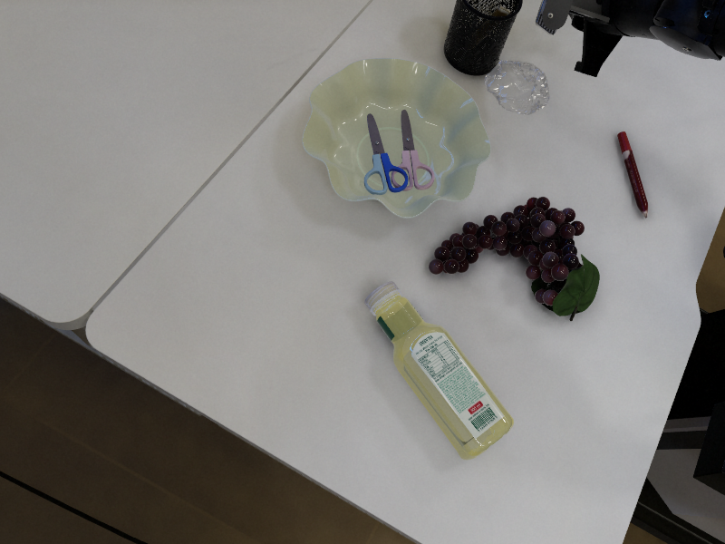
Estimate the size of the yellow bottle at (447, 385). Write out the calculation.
Real size ~ 18.9 cm
Edges: (381, 297), (492, 445)
Size in pixels = sqrt((492 - 381)**2 + (445 - 297)**2) = 185 px
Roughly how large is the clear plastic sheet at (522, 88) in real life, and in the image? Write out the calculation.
Real size ~ 8.4 cm
Edges: (497, 65), (542, 107)
Size in pixels = sqrt((542 - 497)**2 + (107 - 65)**2) = 62 px
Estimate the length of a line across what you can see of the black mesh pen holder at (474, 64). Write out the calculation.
Real size ~ 7.8 cm
Edges: (449, 24), (506, 40)
Size in pixels = sqrt((506 - 449)**2 + (40 - 24)**2) = 59 px
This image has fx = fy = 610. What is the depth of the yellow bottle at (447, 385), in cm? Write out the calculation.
Depth = focal length * real size / size in pixels = 610 * 18.9 / 185 = 62.3 cm
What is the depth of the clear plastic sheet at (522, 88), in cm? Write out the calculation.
Depth = focal length * real size / size in pixels = 610 * 8.4 / 62 = 82.6 cm
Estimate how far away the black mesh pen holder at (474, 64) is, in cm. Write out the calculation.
Depth = focal length * real size / size in pixels = 610 * 7.8 / 59 = 80.6 cm
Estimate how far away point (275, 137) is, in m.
0.748
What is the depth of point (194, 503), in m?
1.245
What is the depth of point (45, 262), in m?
0.633
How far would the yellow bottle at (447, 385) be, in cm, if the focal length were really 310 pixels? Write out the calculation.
Depth = focal length * real size / size in pixels = 310 * 18.9 / 185 = 31.7 cm
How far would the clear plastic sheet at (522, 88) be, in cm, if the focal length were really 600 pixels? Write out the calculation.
Depth = focal length * real size / size in pixels = 600 * 8.4 / 62 = 81.3 cm
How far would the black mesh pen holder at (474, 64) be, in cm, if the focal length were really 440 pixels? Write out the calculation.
Depth = focal length * real size / size in pixels = 440 * 7.8 / 59 = 58.2 cm
